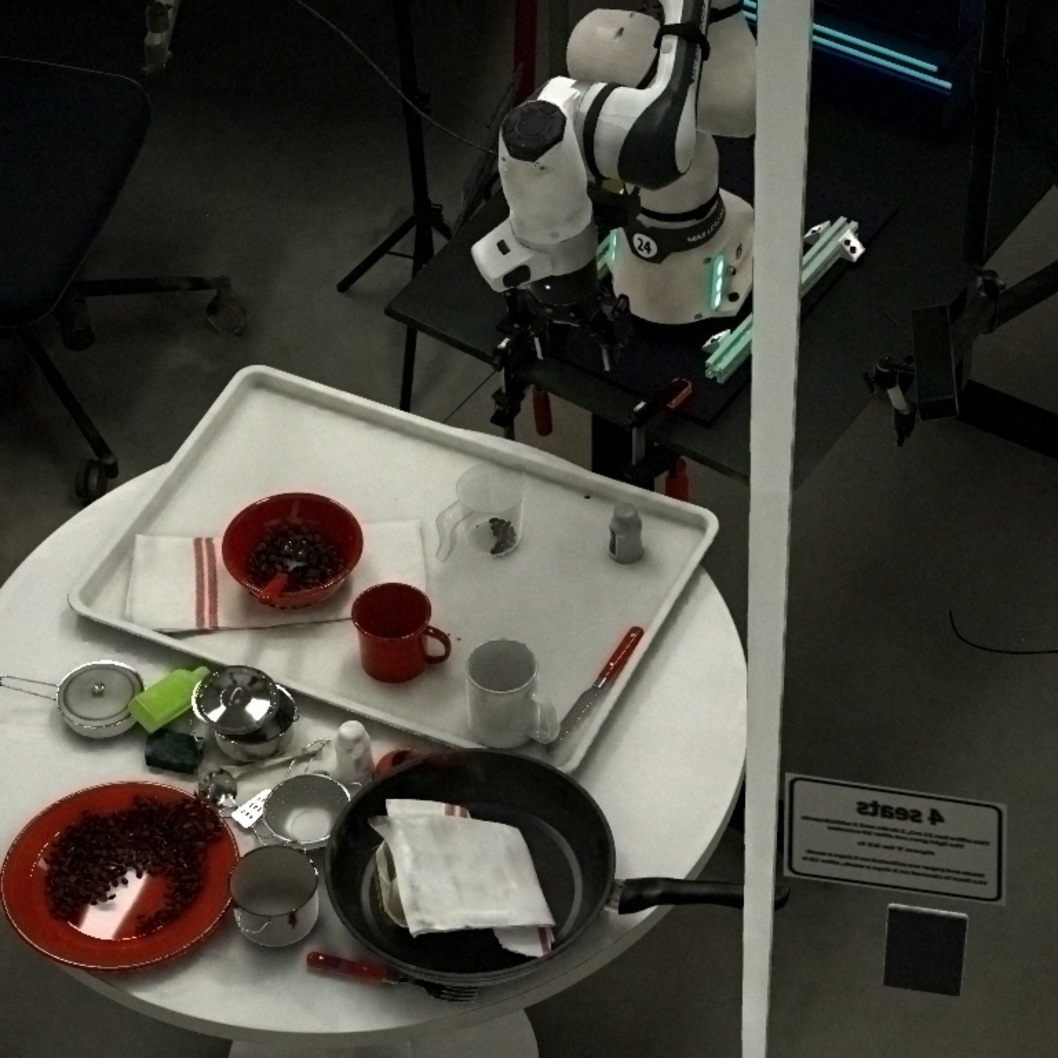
Q1. What's the minimum gripper opening that fits around the steel cup located at (276, 883)? [m] Leave out the unit.
A1. 0.10

Q2. Which one is less deep in the scene, the office chair or the steel cup located at (276, 883)?
A2. steel cup

Q3. How far do you reckon the red bowl located at (248, 525) is from the red plate located at (108, 930)? [m] Leave out the unit.
A3. 0.57

Q4. The red mug located at (380, 628) less wide than 0.2 metres? True or false?
A4. true

Q5. Camera-to-red bowl located at (248, 525) range? [m] Leave out the unit.
A5. 4.22

